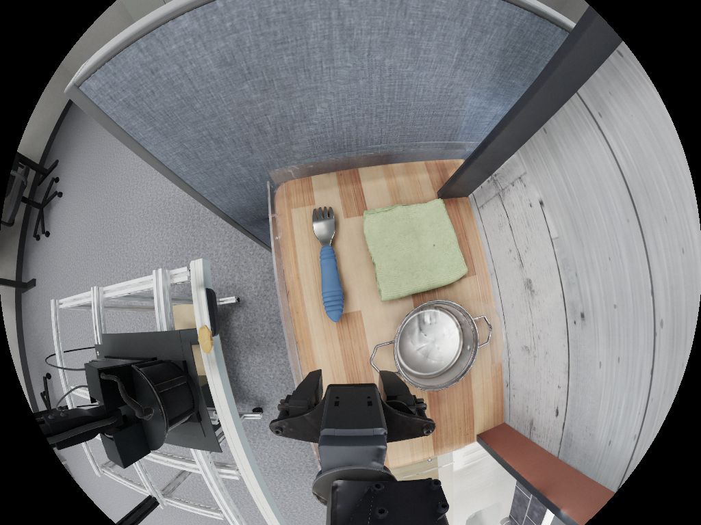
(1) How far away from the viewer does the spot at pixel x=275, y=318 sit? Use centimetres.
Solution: 84.4 cm.
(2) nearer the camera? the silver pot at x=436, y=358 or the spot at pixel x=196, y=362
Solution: The silver pot at x=436, y=358.
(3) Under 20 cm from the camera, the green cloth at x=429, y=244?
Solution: No.
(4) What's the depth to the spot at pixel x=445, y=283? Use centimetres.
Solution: 26.0 cm.
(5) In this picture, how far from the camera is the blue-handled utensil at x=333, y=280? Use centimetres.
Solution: 25.8 cm.
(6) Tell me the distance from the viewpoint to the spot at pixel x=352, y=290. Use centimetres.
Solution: 26.8 cm.
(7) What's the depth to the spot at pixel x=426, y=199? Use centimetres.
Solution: 28.7 cm.
